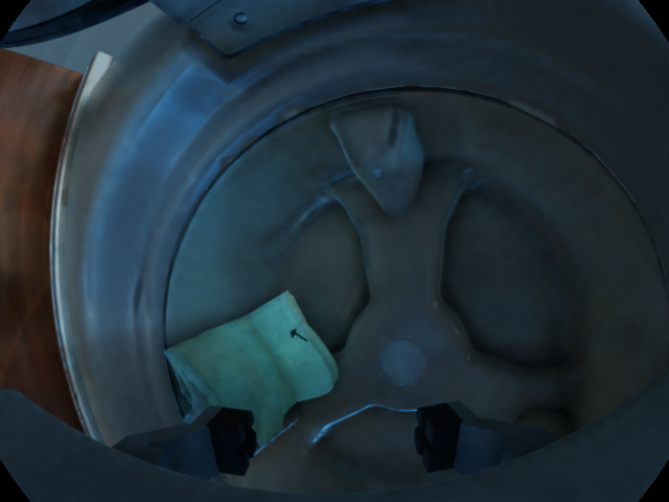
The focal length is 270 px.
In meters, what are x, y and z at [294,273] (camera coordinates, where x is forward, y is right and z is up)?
(0.191, -0.029, -0.016)

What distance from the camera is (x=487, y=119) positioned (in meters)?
0.077

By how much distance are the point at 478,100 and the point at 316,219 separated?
0.131 metres

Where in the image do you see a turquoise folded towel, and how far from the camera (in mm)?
[223, 369], 125 mm

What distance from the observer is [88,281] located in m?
0.091

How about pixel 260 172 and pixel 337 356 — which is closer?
pixel 260 172

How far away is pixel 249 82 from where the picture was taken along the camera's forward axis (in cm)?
8.0

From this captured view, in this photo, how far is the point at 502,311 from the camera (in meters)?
0.138

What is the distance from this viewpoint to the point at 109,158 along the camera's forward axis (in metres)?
0.078

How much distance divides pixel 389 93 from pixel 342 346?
0.502 feet

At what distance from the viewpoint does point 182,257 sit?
0.398 feet

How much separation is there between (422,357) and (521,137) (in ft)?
0.398

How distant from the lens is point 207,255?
0.137m

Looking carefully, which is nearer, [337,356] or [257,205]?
[257,205]

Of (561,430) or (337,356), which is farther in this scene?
(337,356)

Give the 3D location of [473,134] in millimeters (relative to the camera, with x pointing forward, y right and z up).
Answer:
(93, 56, 47)

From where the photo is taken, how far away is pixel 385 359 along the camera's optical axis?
0.149 meters

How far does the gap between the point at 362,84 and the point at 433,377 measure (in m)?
0.149
